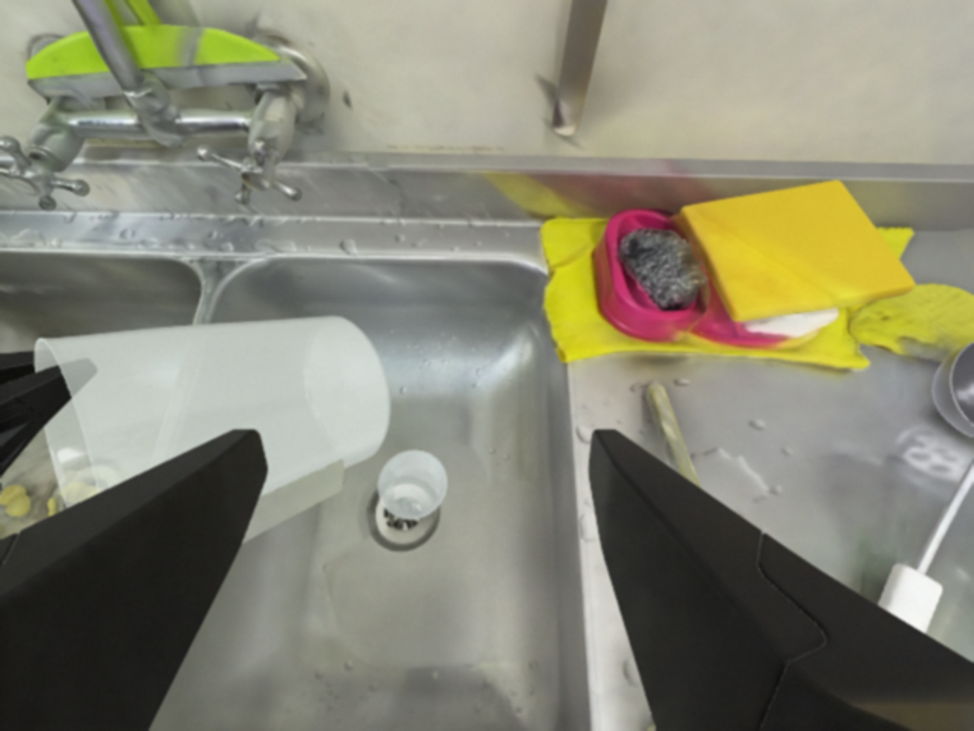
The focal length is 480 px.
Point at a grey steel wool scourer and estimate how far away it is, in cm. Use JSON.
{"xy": [655, 256], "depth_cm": 39.6}
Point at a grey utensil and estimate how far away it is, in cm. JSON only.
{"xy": [906, 588], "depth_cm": 30.4}
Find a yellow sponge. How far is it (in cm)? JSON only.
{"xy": [748, 256], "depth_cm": 39.1}
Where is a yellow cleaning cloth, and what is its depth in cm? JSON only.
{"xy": [577, 291], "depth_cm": 43.2}
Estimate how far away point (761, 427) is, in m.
0.38
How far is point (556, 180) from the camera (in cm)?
42.6
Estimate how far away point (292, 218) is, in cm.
46.7
